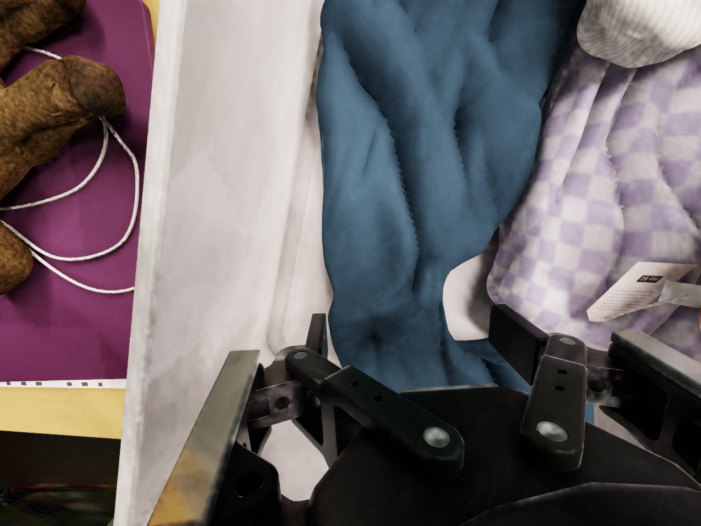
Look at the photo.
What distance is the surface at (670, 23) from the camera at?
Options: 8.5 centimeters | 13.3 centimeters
13.3 centimeters
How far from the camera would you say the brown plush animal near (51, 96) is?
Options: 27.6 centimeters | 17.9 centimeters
17.9 centimeters
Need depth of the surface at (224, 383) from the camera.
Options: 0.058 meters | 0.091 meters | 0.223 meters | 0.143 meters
0.091 meters
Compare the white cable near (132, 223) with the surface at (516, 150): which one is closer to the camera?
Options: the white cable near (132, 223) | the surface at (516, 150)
the surface at (516, 150)
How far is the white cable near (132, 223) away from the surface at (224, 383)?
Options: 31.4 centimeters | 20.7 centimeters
20.7 centimeters
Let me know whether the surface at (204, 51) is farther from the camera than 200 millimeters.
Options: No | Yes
No
